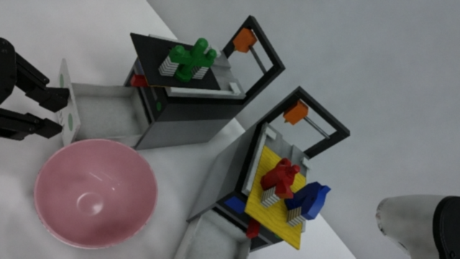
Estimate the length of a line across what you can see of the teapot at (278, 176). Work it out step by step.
Physical size ≈ 4.0 cm
Opposite edges: (266, 173), (293, 180)
Size in the image = sqrt((293 - 266)^2 + (180 - 173)^2) = 28 px
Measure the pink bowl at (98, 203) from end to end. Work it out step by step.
Physical size ≈ 14.8 cm
Opposite edges: (95, 139), (95, 248)
Size in the image = 248 - 139 = 109 px
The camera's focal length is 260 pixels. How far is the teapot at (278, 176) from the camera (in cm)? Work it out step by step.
Distance from the camera = focal length * physical size / size in the image = 260 * 4.0 / 28 = 37.1 cm
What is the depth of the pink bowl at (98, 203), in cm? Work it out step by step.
Distance from the camera = focal length * physical size / size in the image = 260 * 14.8 / 109 = 35.3 cm
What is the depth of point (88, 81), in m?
0.50
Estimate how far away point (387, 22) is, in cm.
47.9
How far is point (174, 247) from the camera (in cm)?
42.9
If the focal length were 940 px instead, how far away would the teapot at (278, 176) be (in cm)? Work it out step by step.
Distance from the camera = focal length * physical size / size in the image = 940 * 4.0 / 28 = 134.3 cm
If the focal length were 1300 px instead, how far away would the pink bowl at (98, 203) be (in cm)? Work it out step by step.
Distance from the camera = focal length * physical size / size in the image = 1300 * 14.8 / 109 = 176.5 cm
